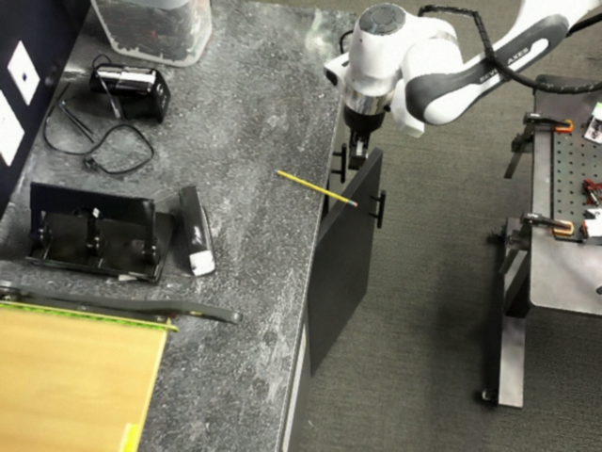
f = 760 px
Estimate depth: the black hole punch near [117, 228]. Answer in m. Roughly is fine. Reply in plain English.
Roughly 1.5 m.
For the black electric pencil sharpener near [151, 90] and point [195, 403], how much farther from the camera is the first, in m? Roughly is fine. Reply in plain English.
Depth difference is 0.2 m.
How far back from point [293, 258] is point [454, 15] along the optical axis, in m? Roughly is fine. Reply in plain English.
Approximately 1.5 m.
Please determine whether point [75, 218] is closer to the camera than point [371, 94]. (Y/N)
N.
